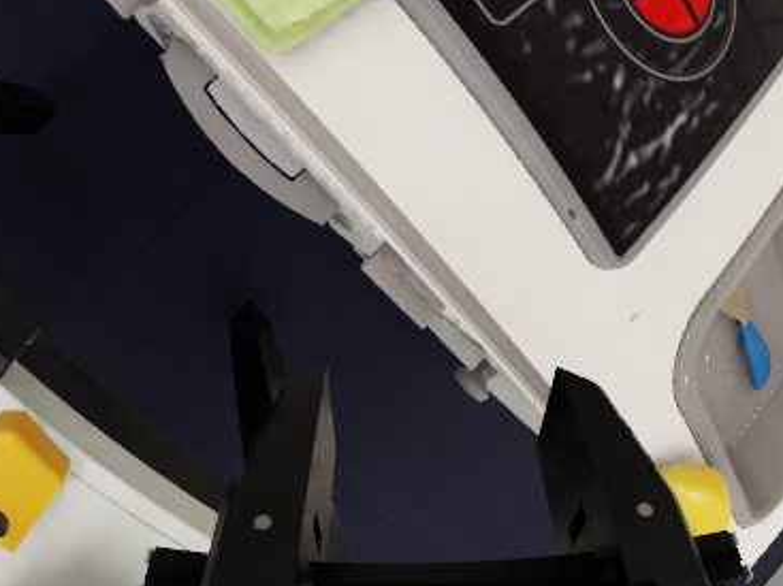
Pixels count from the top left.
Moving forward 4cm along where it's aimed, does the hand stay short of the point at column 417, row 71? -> yep
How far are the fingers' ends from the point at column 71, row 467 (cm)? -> about 12.4cm
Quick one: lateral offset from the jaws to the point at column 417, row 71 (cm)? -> left by 0.3cm
